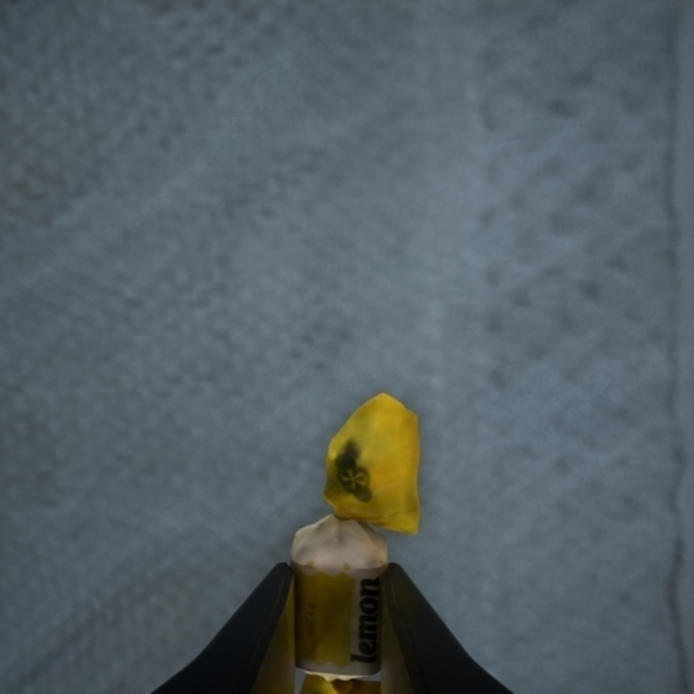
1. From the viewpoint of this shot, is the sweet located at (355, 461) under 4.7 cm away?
no
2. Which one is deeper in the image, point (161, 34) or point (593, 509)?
Point (593, 509) is more distant.
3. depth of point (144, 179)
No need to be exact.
Depth: 16 cm.
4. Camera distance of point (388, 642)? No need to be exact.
I'd say 9 cm.
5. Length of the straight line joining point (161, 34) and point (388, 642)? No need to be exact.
It comes to 12 cm.
